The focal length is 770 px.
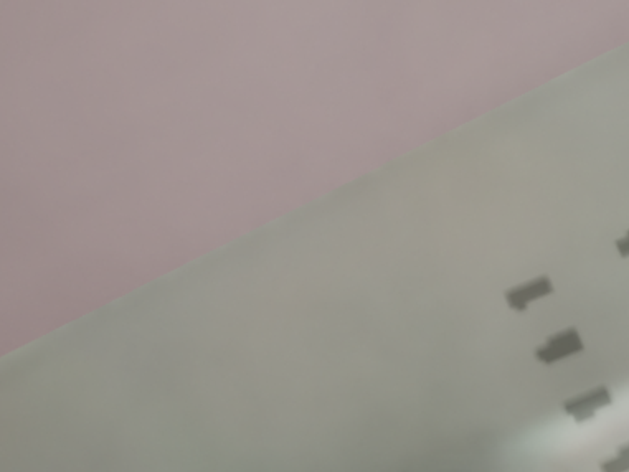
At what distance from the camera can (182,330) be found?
15.8 cm

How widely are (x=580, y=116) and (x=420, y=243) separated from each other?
4.4 cm

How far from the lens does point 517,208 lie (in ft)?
0.518

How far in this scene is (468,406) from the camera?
0.147 meters

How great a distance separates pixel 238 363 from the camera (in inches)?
6.09

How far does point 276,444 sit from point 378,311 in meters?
0.033

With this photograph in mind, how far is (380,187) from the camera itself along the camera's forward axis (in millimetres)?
163

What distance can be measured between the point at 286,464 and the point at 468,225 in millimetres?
60

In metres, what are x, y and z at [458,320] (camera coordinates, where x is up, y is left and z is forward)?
(-0.017, -0.029, 0.152)

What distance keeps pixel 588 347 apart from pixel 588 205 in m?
0.030

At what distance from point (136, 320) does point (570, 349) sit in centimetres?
8.7

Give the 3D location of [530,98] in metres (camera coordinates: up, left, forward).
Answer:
(0.029, -0.046, 0.165)

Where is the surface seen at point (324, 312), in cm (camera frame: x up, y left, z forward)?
(-1.5, -0.2, 15.6)

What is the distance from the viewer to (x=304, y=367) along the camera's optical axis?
0.153 m

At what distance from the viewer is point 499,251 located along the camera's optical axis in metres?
0.156

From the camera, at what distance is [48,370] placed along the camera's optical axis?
159mm

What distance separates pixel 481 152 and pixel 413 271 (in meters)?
0.030

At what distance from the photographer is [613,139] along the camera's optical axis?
0.526ft
